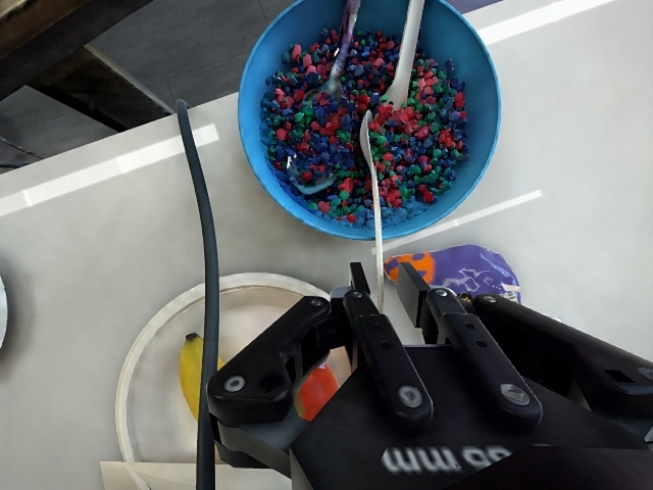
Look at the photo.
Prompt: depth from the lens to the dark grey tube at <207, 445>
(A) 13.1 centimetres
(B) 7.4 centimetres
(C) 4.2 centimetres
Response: (A)

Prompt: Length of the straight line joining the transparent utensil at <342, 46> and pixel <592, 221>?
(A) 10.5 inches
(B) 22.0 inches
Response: (A)

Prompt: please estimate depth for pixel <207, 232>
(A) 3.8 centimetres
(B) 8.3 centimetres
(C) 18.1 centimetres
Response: (C)

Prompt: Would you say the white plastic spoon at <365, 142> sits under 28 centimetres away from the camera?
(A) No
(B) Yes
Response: (B)

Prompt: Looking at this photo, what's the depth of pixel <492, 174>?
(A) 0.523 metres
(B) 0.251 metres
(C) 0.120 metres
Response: (B)

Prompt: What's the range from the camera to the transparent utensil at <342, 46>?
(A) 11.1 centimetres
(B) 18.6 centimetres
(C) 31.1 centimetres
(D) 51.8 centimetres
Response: (B)

